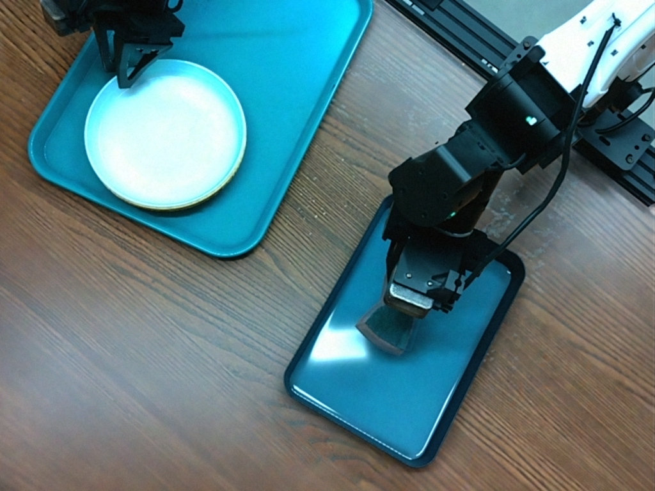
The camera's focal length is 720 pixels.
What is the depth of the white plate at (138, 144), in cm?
82.7
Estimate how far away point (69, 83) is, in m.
0.868
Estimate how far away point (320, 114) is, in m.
0.875
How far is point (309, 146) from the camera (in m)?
0.884
